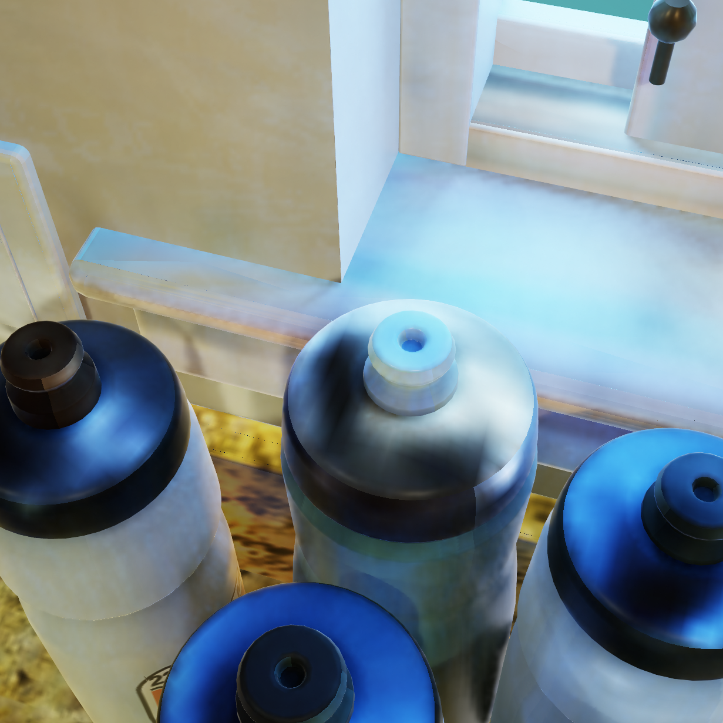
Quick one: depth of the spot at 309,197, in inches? 12.8 inches
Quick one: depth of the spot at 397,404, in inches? 10.2 inches
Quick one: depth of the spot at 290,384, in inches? 10.8 inches
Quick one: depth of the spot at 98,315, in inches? 16.3 inches
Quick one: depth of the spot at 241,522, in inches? 18.4 inches
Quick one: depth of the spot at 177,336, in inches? 14.6 inches
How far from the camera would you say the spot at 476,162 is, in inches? 15.1 inches
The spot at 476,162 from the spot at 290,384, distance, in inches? 5.7 inches
